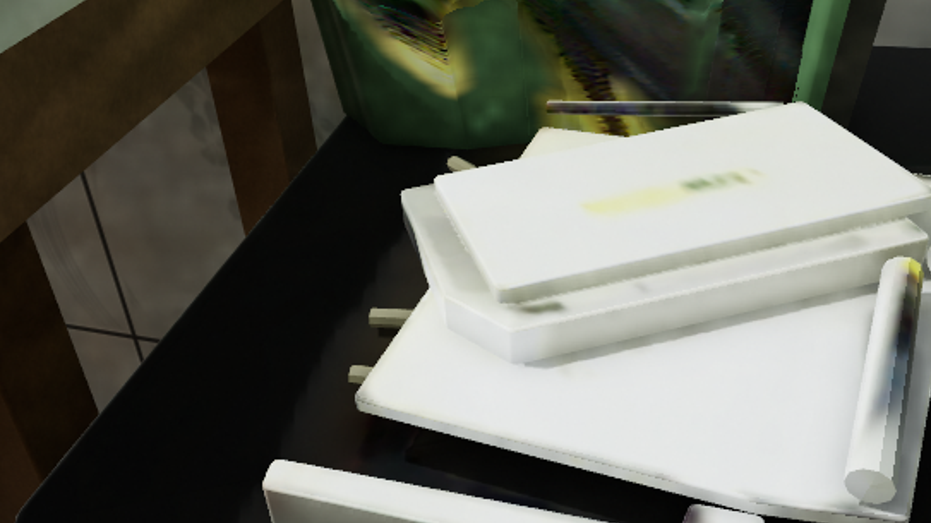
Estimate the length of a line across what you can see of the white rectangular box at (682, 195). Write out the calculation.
True size: about 15.5 cm
Endpoints: (462, 241), (882, 154)
Size in the image = sqrt((882 - 462)^2 + (241 - 154)^2) = 429 px
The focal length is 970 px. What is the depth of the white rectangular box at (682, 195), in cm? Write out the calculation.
Depth = focal length * true size / size in the image = 970 * 15.5 / 429 = 35.0 cm
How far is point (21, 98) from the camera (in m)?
0.366
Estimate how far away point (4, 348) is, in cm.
40.1
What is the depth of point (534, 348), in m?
0.301
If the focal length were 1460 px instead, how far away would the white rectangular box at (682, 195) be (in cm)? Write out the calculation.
Depth = focal length * true size / size in the image = 1460 * 15.5 / 429 = 52.8 cm
